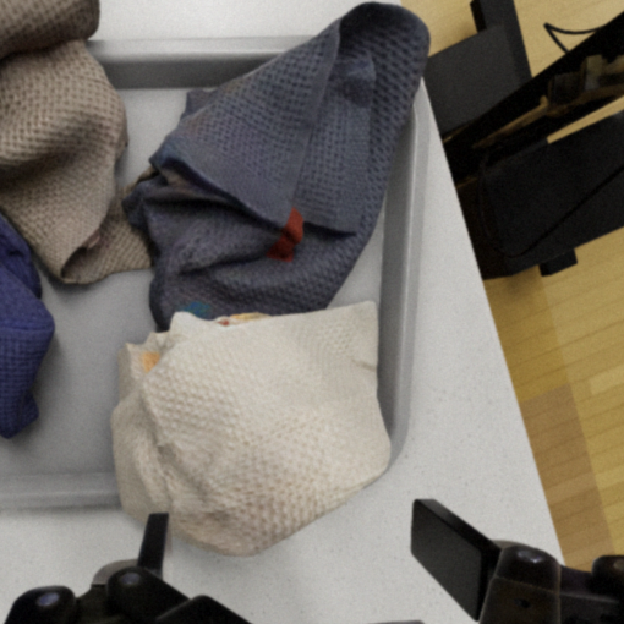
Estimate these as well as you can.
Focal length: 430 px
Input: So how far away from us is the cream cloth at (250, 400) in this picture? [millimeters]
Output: 232
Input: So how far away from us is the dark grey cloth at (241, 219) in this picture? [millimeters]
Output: 286
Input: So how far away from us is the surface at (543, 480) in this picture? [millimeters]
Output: 1378
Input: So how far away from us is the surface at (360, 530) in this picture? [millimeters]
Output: 343
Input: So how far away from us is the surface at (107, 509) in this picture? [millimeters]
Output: 288
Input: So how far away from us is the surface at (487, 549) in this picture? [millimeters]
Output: 119
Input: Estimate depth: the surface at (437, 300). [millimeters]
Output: 363
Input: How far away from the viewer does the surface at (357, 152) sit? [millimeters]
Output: 310
